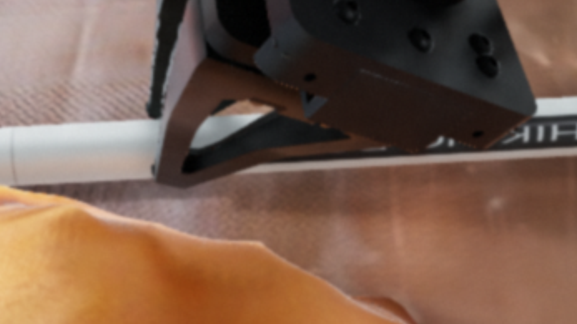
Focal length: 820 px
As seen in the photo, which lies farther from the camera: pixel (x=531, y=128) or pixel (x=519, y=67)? Pixel (x=531, y=128)
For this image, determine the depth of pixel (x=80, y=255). Approx. 178 millimetres
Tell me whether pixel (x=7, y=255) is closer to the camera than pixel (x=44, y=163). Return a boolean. True
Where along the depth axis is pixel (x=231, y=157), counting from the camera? Approx. 236 millimetres
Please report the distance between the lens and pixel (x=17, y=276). Approx. 175 millimetres
